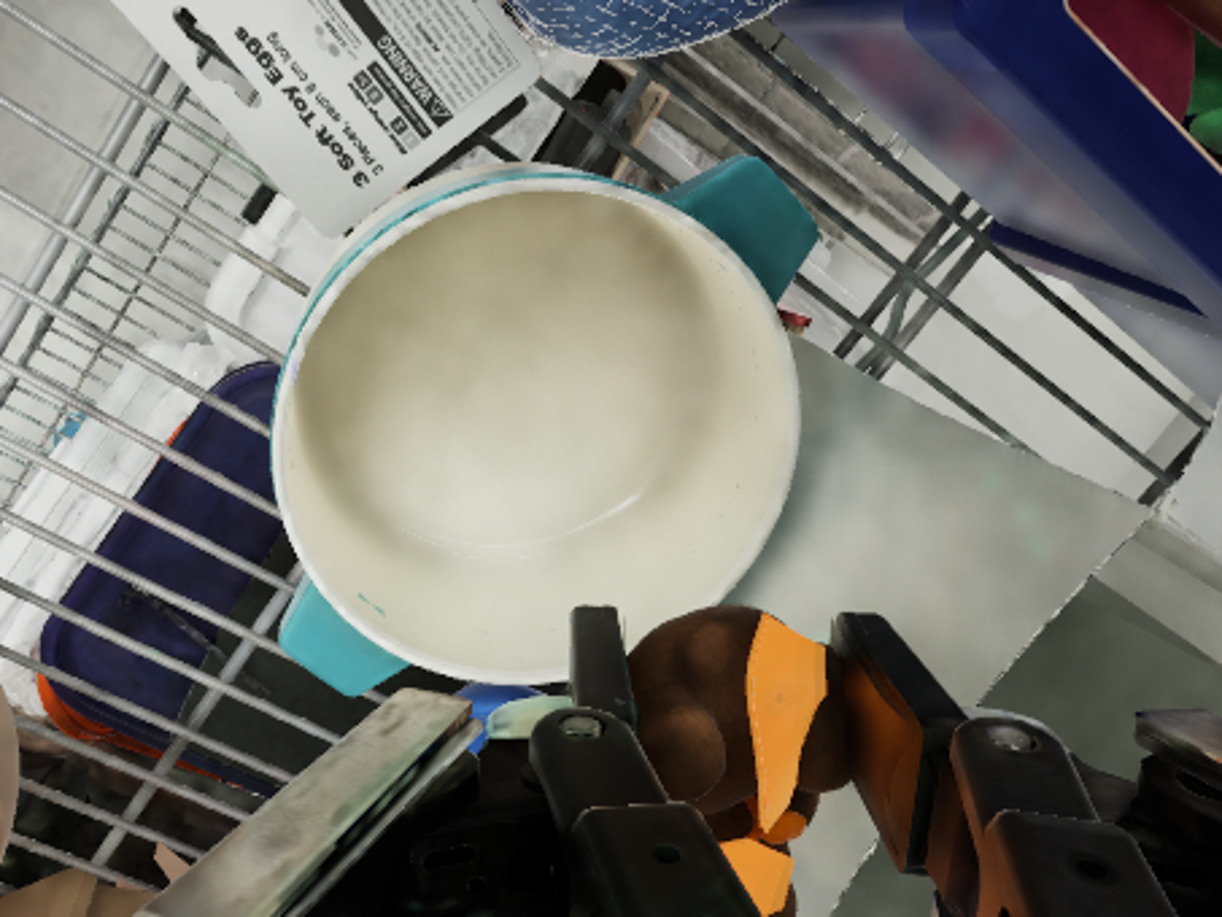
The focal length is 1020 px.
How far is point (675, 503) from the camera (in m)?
0.30
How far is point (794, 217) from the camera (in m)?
0.23
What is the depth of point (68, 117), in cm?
92.3
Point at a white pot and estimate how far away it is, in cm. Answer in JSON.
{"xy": [446, 492], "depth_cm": 29.9}
